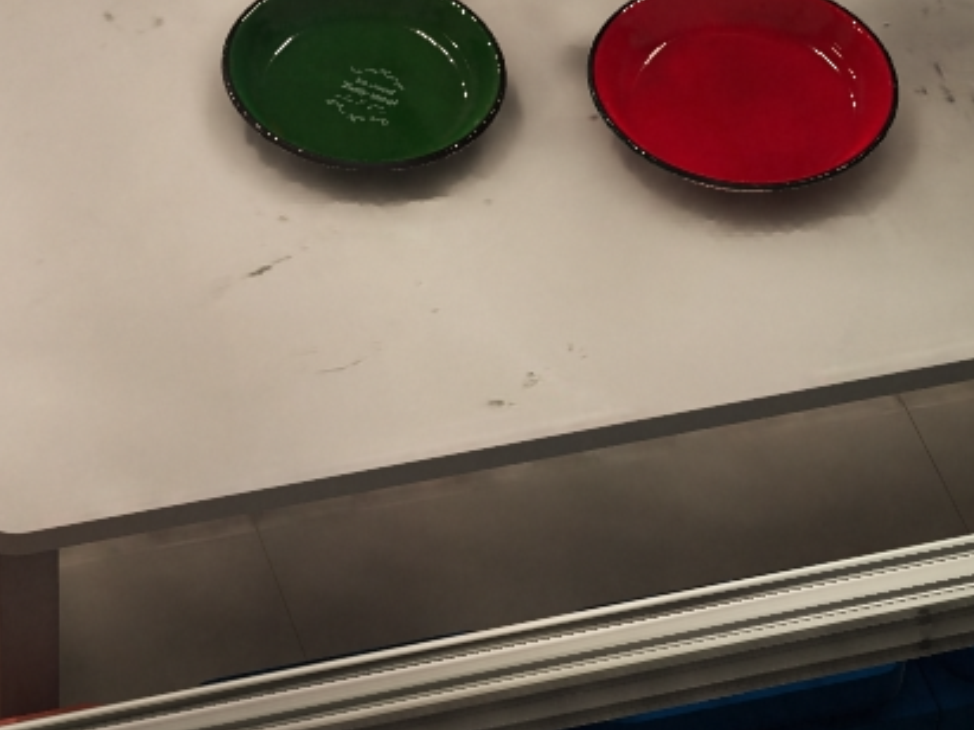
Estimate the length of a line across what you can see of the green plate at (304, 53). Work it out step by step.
Real size ≈ 22.5 cm
Edges: (222, 71), (506, 71)
Size in pixels = 506 − 222 = 284 px
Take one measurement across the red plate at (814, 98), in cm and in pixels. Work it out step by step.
Real size ≈ 24.7 cm
Edges: (587, 82), (898, 82)
Size in pixels = 898 − 587 = 311 px
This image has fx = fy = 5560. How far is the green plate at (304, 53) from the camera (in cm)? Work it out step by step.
Distance from the camera = focal length × real size ÷ size in pixels = 5560 × 22.5 ÷ 284 = 440.5 cm
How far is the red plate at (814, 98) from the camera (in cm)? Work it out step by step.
Distance from the camera = focal length × real size ÷ size in pixels = 5560 × 24.7 ÷ 311 = 441.6 cm
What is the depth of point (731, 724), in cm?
426.6
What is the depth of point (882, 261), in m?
4.313
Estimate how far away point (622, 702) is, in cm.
409.2
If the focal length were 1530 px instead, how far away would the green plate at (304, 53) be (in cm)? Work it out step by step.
Distance from the camera = focal length × real size ÷ size in pixels = 1530 × 22.5 ÷ 284 = 121.2 cm
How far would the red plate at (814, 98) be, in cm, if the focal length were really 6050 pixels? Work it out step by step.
Distance from the camera = focal length × real size ÷ size in pixels = 6050 × 24.7 ÷ 311 = 480.5 cm
